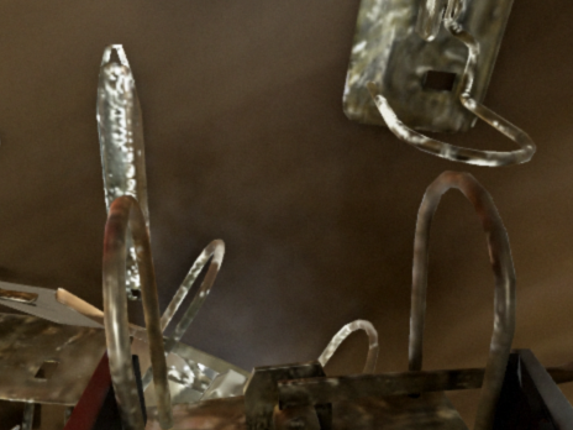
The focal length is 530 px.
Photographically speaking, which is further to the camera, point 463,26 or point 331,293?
point 331,293

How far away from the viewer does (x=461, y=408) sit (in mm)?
295

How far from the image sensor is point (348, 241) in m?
0.245

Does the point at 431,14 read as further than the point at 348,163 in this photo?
No

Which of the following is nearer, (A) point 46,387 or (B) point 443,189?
(B) point 443,189

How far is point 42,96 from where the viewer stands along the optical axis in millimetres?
213

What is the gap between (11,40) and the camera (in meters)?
0.202

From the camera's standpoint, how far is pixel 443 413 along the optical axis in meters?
0.148

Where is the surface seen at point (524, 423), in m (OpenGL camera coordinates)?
(0.044, -0.039, -0.100)

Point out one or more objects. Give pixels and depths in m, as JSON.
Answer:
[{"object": "silver metal strip", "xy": [119, 135], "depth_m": 0.216}, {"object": "silver metal clip", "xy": [425, 31], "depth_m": 0.185}]

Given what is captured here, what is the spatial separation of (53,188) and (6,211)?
0.026 metres

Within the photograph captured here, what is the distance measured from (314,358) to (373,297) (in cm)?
4.8

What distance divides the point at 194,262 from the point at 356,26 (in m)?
0.126

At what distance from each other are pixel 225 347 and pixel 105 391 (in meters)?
0.177

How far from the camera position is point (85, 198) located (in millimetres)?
234

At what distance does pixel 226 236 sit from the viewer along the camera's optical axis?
0.243m

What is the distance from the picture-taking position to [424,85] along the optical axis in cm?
21.0

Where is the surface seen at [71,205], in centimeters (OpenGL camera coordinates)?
(-9.6, 0.4, -23.5)
